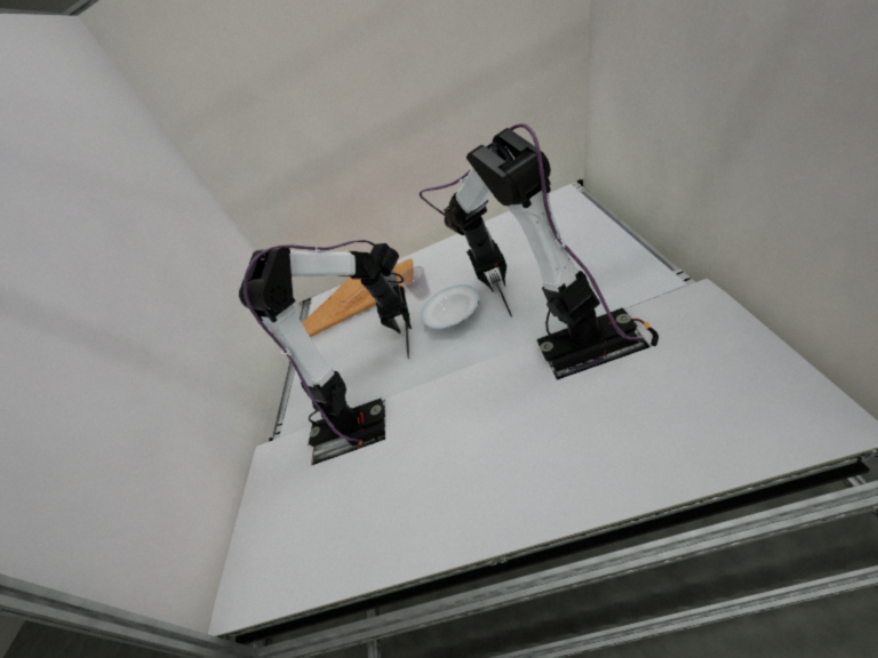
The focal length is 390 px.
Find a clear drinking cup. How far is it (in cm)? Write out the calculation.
Pixel: (420, 287)
Opposite edges: (410, 268), (421, 301)
Size in pixels = √((421 - 410)² + (301 - 268)²) = 35 px
Real size ≈ 11.3 cm
Distance from the camera = focal length · real size / size in pixels = 390 · 11.3 / 35 = 125.9 cm
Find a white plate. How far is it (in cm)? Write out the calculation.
Pixel: (434, 310)
Opposite edges: (421, 321), (478, 292)
Size in pixels = √((478 - 421)² + (321 - 292)²) = 64 px
Real size ≈ 18.1 cm
Distance from the camera = focal length · real size / size in pixels = 390 · 18.1 / 64 = 110.3 cm
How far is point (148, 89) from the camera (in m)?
1.155
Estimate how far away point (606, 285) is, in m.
0.980
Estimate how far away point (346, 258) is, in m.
0.907
